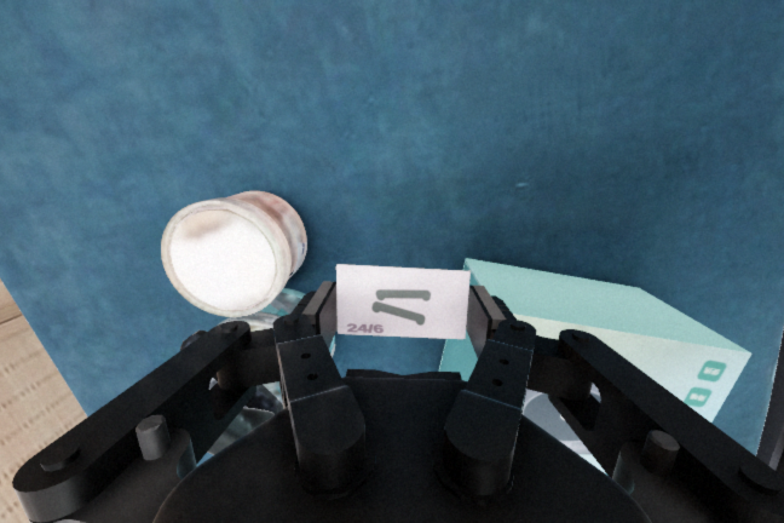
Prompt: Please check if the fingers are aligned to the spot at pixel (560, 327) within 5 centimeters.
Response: No.

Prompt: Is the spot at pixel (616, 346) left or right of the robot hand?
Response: right

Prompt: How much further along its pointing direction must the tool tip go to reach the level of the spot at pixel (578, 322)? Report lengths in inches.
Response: 1.5

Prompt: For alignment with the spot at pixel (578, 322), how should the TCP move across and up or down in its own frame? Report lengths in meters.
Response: right: 0.109, down: 0.030

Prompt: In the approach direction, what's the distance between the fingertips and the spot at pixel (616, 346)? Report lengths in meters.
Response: 0.035

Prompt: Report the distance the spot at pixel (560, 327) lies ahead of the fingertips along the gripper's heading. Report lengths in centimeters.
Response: 3.5

